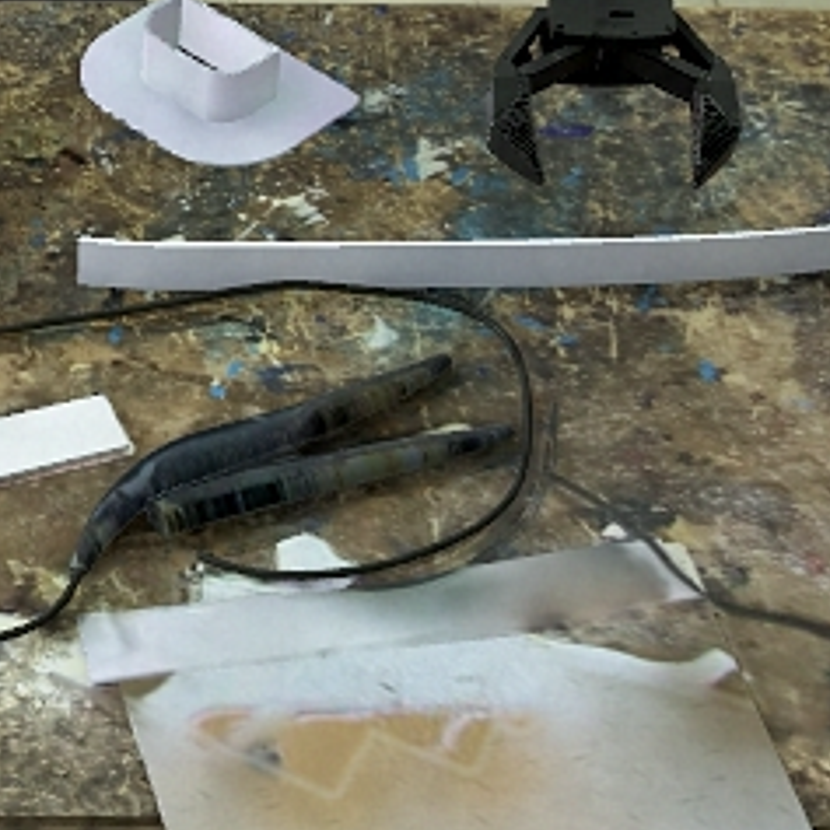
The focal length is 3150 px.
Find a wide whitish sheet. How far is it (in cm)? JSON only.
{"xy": [285, 821], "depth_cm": 179.6}
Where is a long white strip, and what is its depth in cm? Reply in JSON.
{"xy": [821, 253], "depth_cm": 210.7}
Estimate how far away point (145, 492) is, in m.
1.96
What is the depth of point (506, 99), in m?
2.00
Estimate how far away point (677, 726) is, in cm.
184.3
